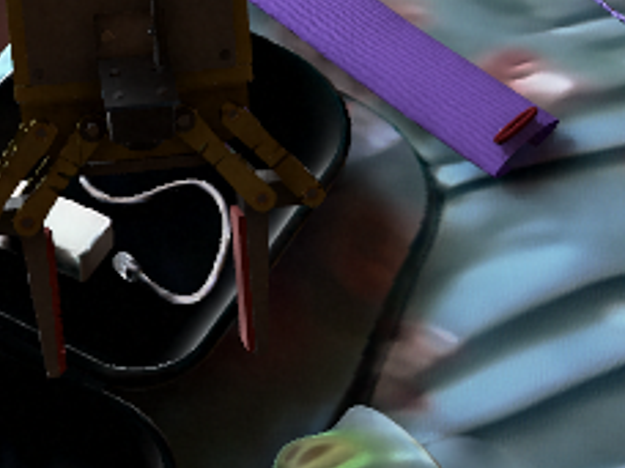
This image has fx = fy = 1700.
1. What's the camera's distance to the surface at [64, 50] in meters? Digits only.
0.636
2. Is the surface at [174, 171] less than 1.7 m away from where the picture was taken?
Yes
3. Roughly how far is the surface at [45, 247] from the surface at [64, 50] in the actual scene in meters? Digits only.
0.079
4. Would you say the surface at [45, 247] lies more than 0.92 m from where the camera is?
No
